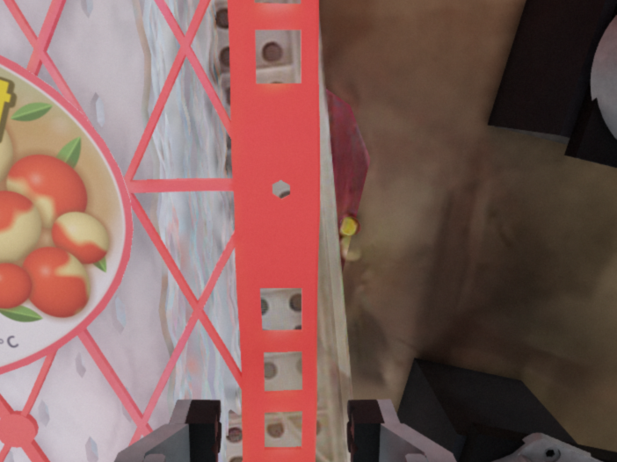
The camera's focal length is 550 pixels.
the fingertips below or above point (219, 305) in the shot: below
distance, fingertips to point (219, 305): 14.1 centimeters
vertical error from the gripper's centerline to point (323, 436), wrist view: 13.2 centimeters down
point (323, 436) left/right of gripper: right
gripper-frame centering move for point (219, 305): 3.7 centimeters left and 1.1 centimeters down
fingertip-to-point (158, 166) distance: 9.6 centimeters
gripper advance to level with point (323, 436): 18.8 centimeters
